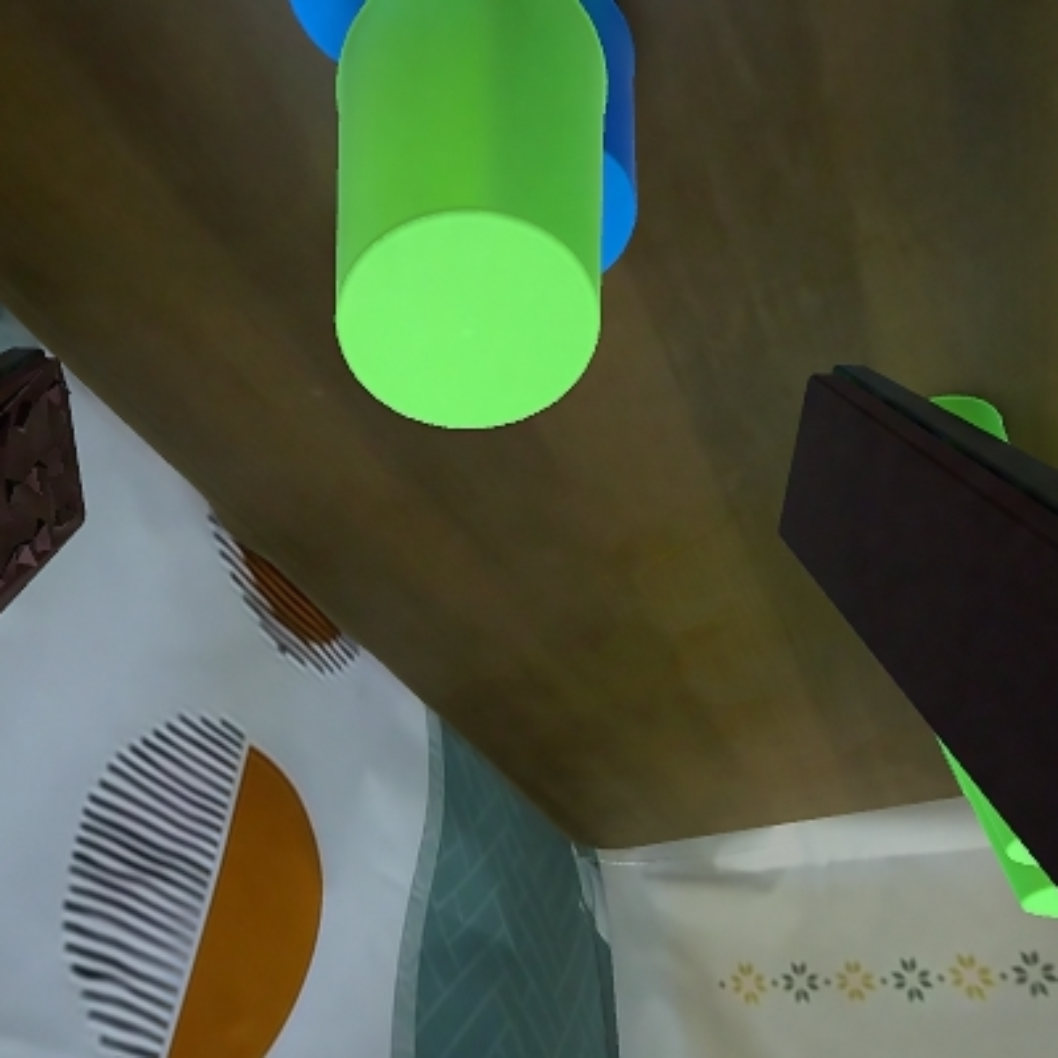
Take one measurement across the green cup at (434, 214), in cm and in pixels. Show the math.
Actual size ≈ 4.4 cm
Endpoints: (339, 214), (603, 214)
Apparent size = 603 − 339 = 264 px
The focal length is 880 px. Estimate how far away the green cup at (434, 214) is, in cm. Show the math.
Distance from the camera = focal length × actual size / apparent size = 880 × 4.4 / 264 = 14.7 cm
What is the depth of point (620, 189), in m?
0.210
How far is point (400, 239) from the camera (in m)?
0.129
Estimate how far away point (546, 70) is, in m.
0.154
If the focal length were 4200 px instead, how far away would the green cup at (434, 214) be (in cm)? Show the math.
Distance from the camera = focal length × actual size / apparent size = 4200 × 4.4 / 264 = 70.0 cm
